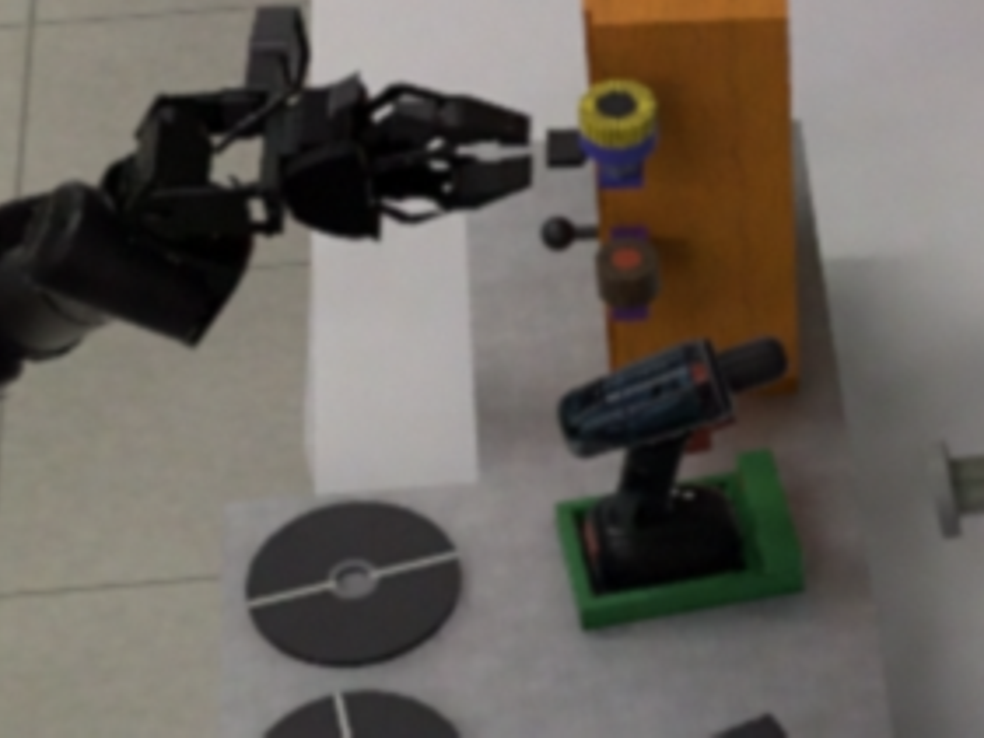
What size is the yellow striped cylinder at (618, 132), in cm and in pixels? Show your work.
Real size ~ 6.0 cm
Opposite edges: (618, 80), (618, 177)
Size in pixels = 177 - 80 = 97 px
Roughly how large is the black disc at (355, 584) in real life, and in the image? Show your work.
Real size ~ 14.1 cm
Opposite edges: (246, 584), (462, 584)
Size in pixels = 462 - 246 = 216 px
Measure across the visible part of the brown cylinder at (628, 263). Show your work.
Real size ~ 4.7 cm
Opposite edges: (628, 238), (628, 310)
Size in pixels = 310 - 238 = 72 px
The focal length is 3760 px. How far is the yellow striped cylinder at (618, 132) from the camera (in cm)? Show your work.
Depth = focal length * real size / size in pixels = 3760 * 6.0 / 97 = 232.6 cm
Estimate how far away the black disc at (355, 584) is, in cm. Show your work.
Depth = focal length * real size / size in pixels = 3760 * 14.1 / 216 = 245.4 cm
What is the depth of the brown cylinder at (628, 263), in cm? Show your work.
Depth = focal length * real size / size in pixels = 3760 * 4.7 / 72 = 245.4 cm
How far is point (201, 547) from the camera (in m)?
3.788
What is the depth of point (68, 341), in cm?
257.5
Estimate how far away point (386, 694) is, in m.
2.356
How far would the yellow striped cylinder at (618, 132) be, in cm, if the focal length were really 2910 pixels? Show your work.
Depth = focal length * real size / size in pixels = 2910 * 6.0 / 97 = 180.0 cm
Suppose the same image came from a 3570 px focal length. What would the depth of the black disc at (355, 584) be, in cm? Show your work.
Depth = focal length * real size / size in pixels = 3570 * 14.1 / 216 = 233.0 cm
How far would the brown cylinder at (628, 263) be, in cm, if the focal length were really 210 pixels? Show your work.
Depth = focal length * real size / size in pixels = 210 * 4.7 / 72 = 13.7 cm
